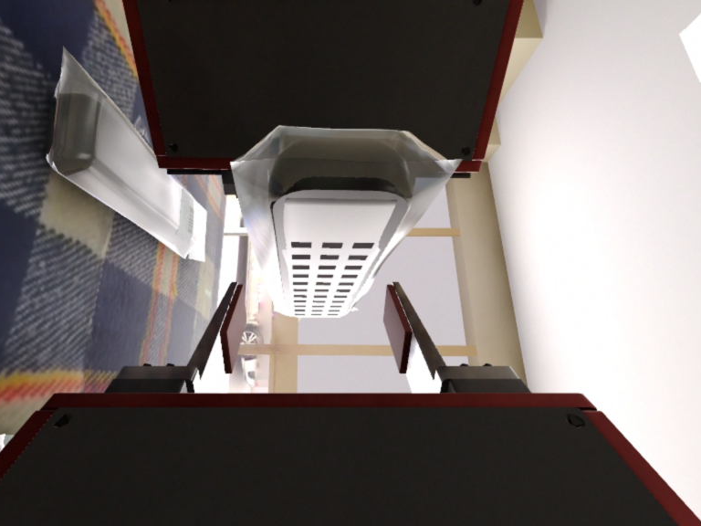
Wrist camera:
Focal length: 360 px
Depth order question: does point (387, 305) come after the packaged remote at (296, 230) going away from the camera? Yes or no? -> Yes
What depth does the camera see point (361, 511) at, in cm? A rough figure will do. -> Around 8 centimetres
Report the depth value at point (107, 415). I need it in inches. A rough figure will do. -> Around 4 inches
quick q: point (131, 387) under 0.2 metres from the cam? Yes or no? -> Yes
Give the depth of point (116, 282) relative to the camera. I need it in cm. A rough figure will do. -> Around 22 centimetres
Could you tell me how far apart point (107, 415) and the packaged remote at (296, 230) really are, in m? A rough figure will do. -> Around 0.07 metres
